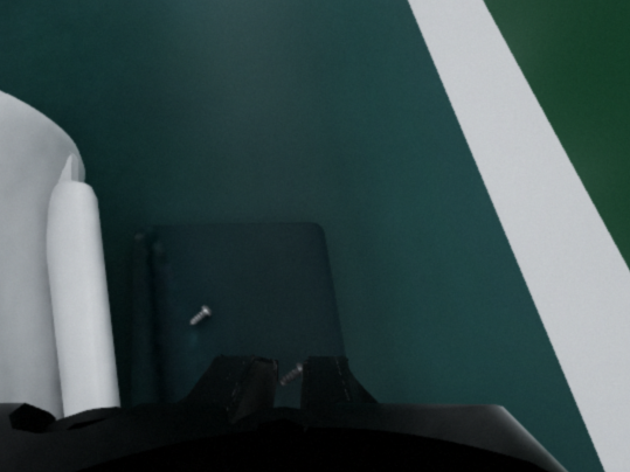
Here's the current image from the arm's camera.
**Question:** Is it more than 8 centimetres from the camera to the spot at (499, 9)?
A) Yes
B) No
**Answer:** A

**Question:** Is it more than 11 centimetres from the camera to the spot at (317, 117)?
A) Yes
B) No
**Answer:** A

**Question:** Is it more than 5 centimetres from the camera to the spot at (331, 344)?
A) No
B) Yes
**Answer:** B

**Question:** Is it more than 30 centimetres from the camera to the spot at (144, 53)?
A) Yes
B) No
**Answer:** B

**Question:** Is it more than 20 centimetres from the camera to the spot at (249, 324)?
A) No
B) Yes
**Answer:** A

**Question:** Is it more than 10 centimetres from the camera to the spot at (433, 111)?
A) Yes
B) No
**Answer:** A

